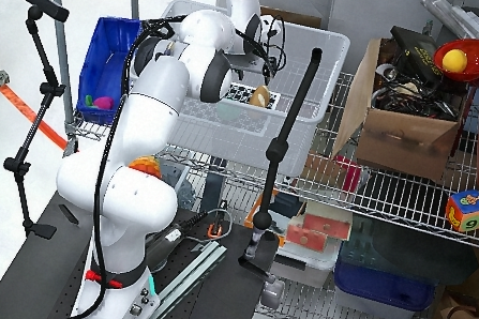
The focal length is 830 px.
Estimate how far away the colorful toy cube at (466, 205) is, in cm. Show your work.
Physical size ≈ 10.5 cm
Edges: (461, 191), (474, 229)
Apparent size = √((474 - 461)² + (229 - 191)²) = 40 px
Depth = focal length · physical size / apparent size = 830 · 10.5 / 40 = 217.9 cm
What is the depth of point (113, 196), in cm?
159.4
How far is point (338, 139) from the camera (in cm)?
234.9
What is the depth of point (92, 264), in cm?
177.5
